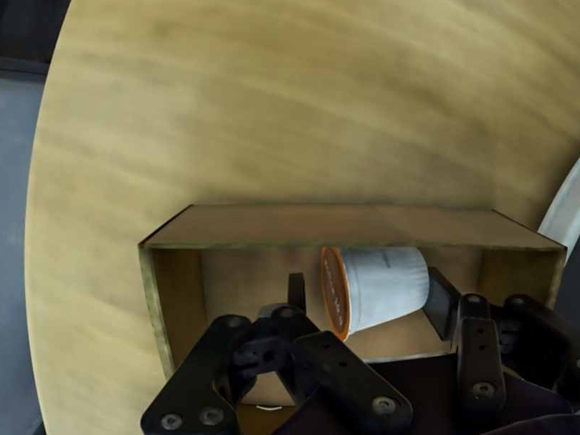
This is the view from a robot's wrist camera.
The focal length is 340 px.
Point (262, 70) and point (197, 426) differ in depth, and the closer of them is point (197, 426).
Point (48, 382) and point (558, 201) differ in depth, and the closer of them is point (558, 201).
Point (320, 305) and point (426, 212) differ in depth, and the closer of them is point (426, 212).
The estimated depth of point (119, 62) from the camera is 16.1 centimeters.
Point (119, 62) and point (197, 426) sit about 18.2 centimeters from each other.
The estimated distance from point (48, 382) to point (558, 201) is 41.4 centimeters.
